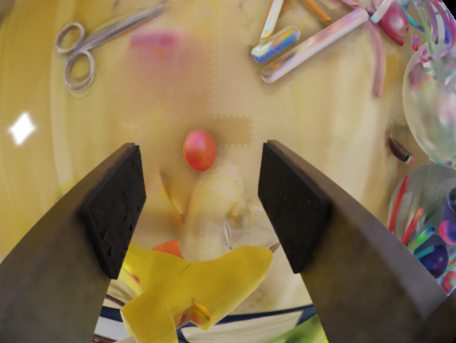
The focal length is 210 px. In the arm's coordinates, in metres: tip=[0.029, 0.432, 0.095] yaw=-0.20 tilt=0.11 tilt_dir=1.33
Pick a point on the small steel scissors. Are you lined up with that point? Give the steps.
Small steel scissors: pixel (133, 21)
Where the gripper would land: (199, 147)
Gap right in the image ~ -0.043 m
Gap up in the image ~ 0.089 m
Image right, in the arm's axes = (cos(yaw), sin(yaw)) = (cos(-0.20), sin(-0.20)) = (0.980, -0.199)
Image up, in the arm's axes = (-sin(yaw), cos(yaw)) = (0.199, 0.980)
Move = gap right * image right + gap up * image up = -0.043 * (0.980, -0.199) + 0.089 * (0.199, 0.980) = (-0.024, 0.096) m
Goal = tip + move = (0.029, 0.432) + (-0.024, 0.096) = (0.005, 0.528) m
Length of the move = sqrt((-0.024)**2 + 0.096**2) = 0.099 m
Lined up (within 0.02 m)? 0.099 >= 0.02, so no
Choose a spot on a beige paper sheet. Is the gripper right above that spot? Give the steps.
Beige paper sheet: pixel (239, 334)
Where the gripper would land: (199, 147)
Gap right in the image ~ 0.048 m
Gap up in the image ~ -0.248 m
Image right, in the arm's axes = (cos(yaw), sin(yaw)) = (cos(-0.20), sin(-0.20)) = (0.980, -0.199)
Image up, in the arm's axes = (-sin(yaw), cos(yaw)) = (0.199, 0.980)
Move = gap right * image right + gap up * image up = 0.048 * (0.980, -0.199) + (-0.248) * (0.199, 0.980) = (-0.002, -0.253) m
Goal = tip + move = (0.029, 0.432) + (-0.002, -0.253) = (0.027, 0.179) m
Length of the move = sqrt((-0.002)**2 + (-0.253)**2) = 0.253 m
Lined up (within 0.02 m)? 0.253 >= 0.02, so no
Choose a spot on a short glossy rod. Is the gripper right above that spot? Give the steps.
Short glossy rod: pixel (261, 53)
Where the gripper would land: (199, 147)
Gap right in the image ~ 0.039 m
Gap up in the image ~ 0.060 m
Image right, in the arm's axes = (cos(yaw), sin(yaw)) = (cos(-0.20), sin(-0.20)) = (0.980, -0.199)
Image up, in the arm's axes = (-sin(yaw), cos(yaw)) = (0.199, 0.980)
Move = gap right * image right + gap up * image up = 0.039 * (0.980, -0.199) + 0.060 * (0.199, 0.980) = (0.050, 0.051) m
Goal = tip + move = (0.029, 0.432) + (0.050, 0.051) = (0.079, 0.483) m
Length of the move = sqrt(0.050**2 + 0.051**2) = 0.071 m
Lined up (within 0.02 m)? 0.071 >= 0.02, so no
